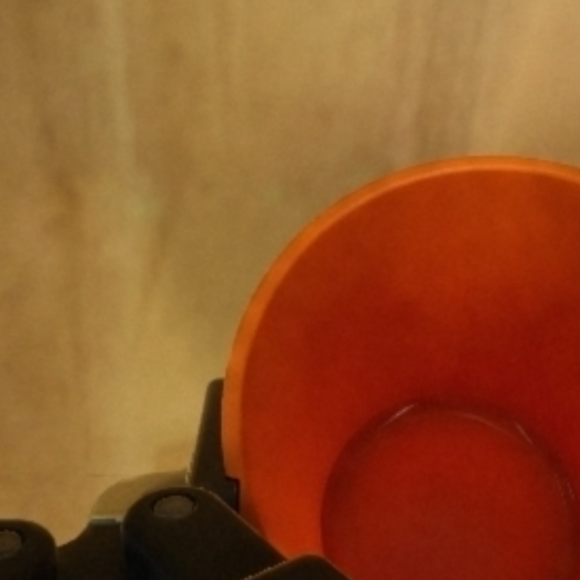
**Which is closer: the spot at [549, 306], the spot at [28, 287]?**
In the depth comparison of the spot at [549, 306] and the spot at [28, 287], the closer one is the spot at [549, 306].

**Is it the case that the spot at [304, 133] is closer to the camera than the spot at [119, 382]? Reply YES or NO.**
YES.

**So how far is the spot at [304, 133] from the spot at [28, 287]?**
Taking depth into account, the spot at [304, 133] and the spot at [28, 287] are 75 mm apart.

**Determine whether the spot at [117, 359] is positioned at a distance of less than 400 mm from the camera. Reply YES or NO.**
YES.

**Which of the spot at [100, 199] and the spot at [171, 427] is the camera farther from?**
Of the spot at [100, 199] and the spot at [171, 427], the more remote from the camera is the spot at [171, 427].

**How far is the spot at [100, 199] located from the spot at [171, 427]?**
The real-world distance between the spot at [100, 199] and the spot at [171, 427] is approximately 70 mm.

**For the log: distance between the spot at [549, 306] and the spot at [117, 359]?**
The distance from the spot at [549, 306] to the spot at [117, 359] is 115 mm.

